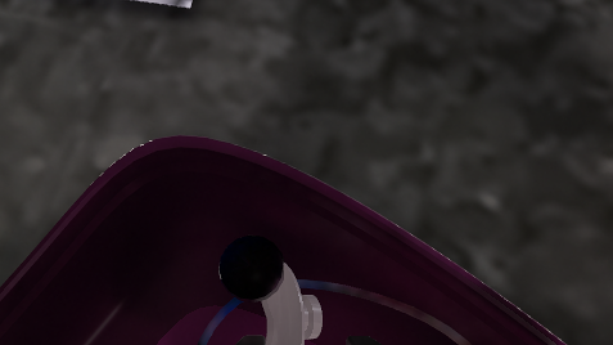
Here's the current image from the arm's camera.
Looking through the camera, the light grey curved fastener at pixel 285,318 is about 115 millimeters away.
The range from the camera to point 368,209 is 101 millimeters.
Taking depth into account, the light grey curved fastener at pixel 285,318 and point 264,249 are 16 millimeters apart.
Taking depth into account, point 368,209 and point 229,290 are 33 millimeters apart.
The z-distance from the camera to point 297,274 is 125 millimeters.
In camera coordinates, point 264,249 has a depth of 111 millimeters.
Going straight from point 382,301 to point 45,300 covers 67 millimeters.
